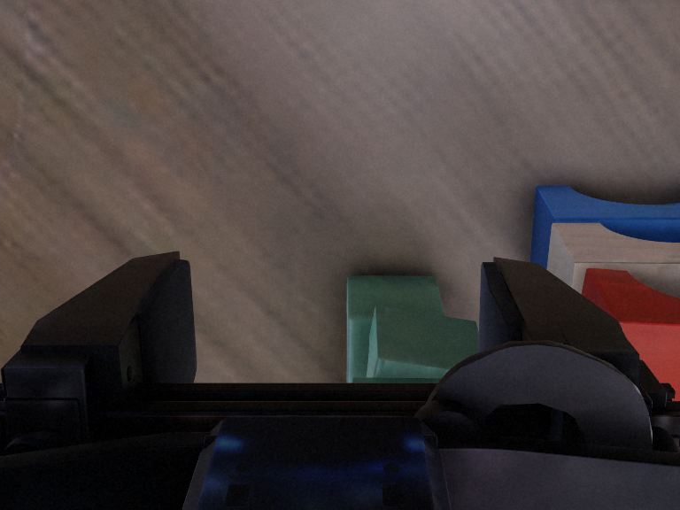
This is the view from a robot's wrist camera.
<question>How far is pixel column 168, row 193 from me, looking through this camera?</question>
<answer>28 cm</answer>
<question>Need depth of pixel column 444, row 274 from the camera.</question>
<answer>29 cm</answer>
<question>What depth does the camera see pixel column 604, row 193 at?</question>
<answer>28 cm</answer>
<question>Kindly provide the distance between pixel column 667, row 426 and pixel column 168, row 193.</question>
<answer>19 cm</answer>
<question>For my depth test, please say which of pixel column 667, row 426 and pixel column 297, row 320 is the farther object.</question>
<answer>Pixel column 297, row 320</answer>
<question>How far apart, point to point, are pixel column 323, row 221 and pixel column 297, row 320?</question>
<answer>4 cm</answer>
